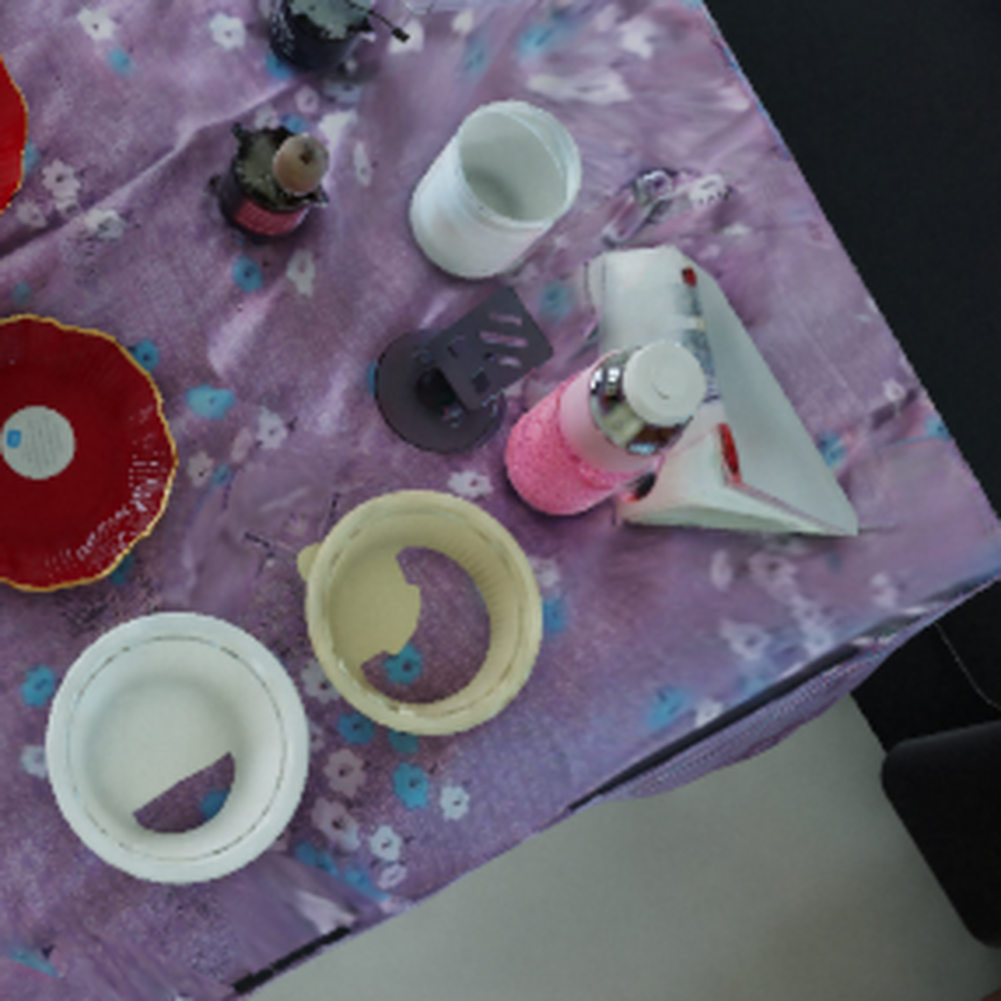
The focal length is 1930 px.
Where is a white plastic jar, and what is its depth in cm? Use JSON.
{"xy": [498, 183], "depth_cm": 135.3}
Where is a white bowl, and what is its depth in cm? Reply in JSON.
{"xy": [162, 677], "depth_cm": 119.3}
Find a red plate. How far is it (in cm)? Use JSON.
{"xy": [22, 400], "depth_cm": 122.9}
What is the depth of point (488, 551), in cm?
123.5
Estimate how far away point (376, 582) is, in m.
1.245
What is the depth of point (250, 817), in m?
1.147
